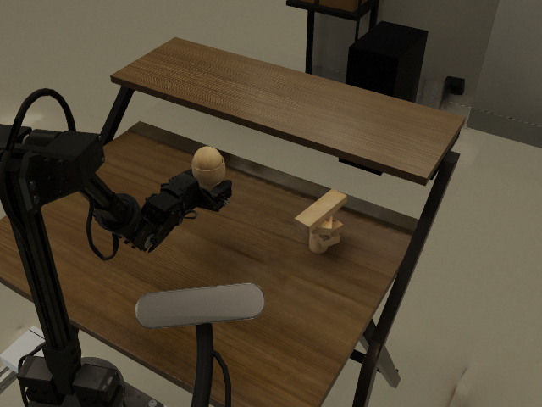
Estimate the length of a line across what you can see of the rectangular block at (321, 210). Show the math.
Actual size ≈ 3.2 cm
Endpoints: (314, 202), (327, 218)
Size in the image = √((327 − 314)² + (218 − 202)²) = 21 px
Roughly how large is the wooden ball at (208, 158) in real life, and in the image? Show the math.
Actual size ≈ 4.1 cm
Endpoints: (193, 158), (221, 158)
Size in the image = 221 − 193 = 28 px
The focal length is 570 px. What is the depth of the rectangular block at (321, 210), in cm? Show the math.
Distance from the camera = focal length × actual size ÷ size in the image = 570 × 3.2 ÷ 21 = 86.9 cm
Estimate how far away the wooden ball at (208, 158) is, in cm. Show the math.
Distance from the camera = focal length × actual size ÷ size in the image = 570 × 4.1 ÷ 28 = 83.5 cm
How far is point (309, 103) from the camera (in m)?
1.018
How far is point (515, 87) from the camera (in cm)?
231.2
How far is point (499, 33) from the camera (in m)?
2.225
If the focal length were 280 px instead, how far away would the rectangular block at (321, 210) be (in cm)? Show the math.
Distance from the camera = focal length × actual size ÷ size in the image = 280 × 3.2 ÷ 21 = 42.7 cm
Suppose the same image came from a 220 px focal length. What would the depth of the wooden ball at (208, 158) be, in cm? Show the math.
Distance from the camera = focal length × actual size ÷ size in the image = 220 × 4.1 ÷ 28 = 32.2 cm
